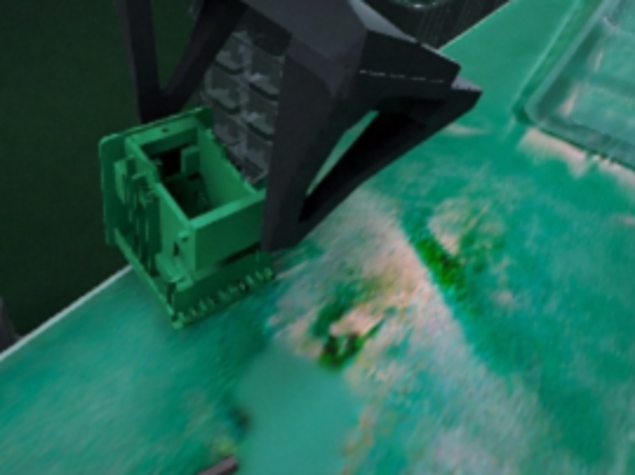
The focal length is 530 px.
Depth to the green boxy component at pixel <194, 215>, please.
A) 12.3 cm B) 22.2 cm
B
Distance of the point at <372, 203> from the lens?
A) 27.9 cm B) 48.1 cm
A
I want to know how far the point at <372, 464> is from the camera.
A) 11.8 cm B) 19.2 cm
B
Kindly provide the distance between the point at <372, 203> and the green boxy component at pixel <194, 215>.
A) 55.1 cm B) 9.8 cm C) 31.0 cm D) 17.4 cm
B
